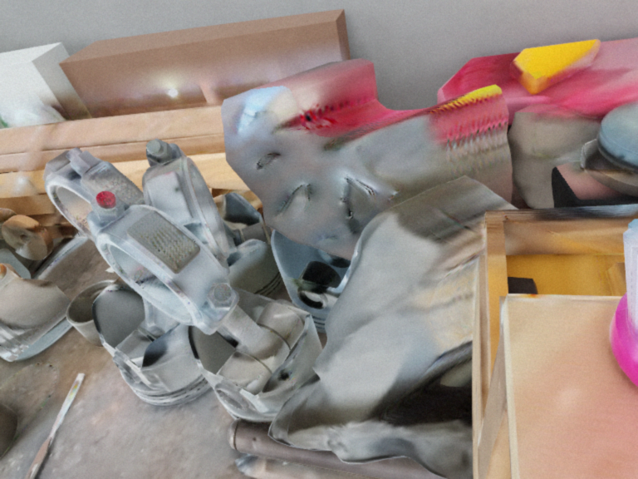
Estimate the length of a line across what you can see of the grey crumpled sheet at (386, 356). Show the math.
Real size ≈ 17.3 cm
Opposite edges: (369, 463), (414, 196)
Size in pixels = sqrt((414 - 369)^2 + (463 - 196)^2) = 271 px
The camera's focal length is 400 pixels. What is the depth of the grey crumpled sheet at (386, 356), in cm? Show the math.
Distance = focal length * real size / size in pixels = 400 * 17.3 / 271 = 25.5 cm
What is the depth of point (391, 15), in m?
0.543
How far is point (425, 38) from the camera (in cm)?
55.2
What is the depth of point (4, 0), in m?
0.693
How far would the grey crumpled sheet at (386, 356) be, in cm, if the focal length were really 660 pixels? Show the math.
Distance = focal length * real size / size in pixels = 660 * 17.3 / 271 = 42.1 cm
